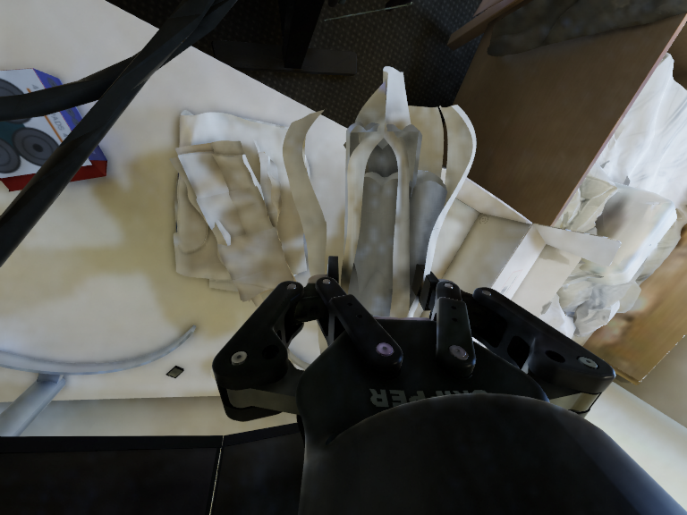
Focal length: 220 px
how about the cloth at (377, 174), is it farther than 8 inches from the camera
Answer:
Nope.
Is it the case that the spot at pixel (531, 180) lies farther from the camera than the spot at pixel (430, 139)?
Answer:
Yep.
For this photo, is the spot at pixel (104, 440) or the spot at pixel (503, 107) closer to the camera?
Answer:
The nearer one is the spot at pixel (104, 440).
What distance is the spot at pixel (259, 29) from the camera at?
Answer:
Depth: 40.0 inches.
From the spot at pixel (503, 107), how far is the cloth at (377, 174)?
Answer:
About 43.4 inches.
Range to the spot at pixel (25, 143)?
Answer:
Maybe 11.4 inches.
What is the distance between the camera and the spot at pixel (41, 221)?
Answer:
It's roughly 13.9 inches from the lens.
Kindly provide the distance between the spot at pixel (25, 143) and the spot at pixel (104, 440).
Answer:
~16.6 inches
